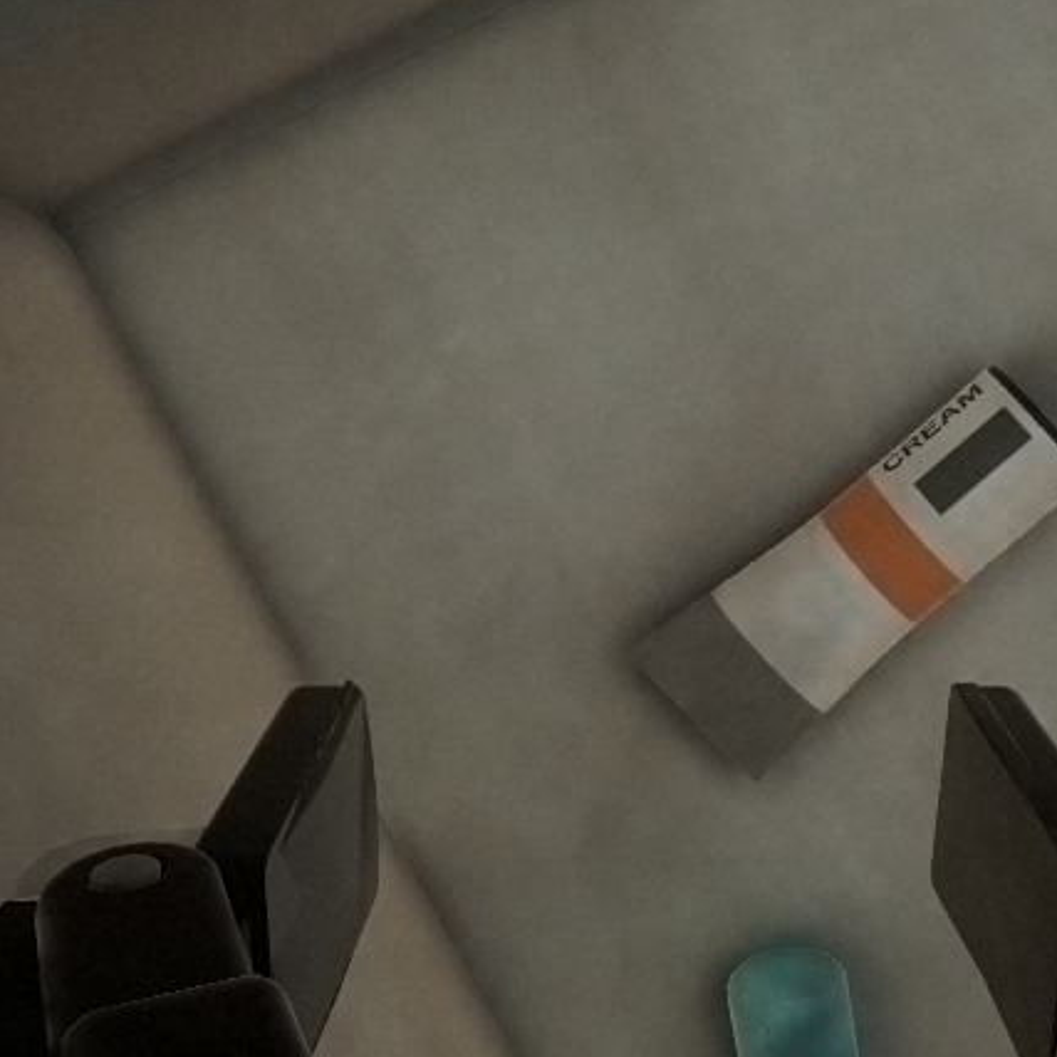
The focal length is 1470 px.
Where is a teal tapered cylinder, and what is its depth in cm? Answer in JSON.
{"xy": [783, 993], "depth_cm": 31.7}
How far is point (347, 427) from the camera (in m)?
0.315
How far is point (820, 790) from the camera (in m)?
0.330
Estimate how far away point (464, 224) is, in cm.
30.5
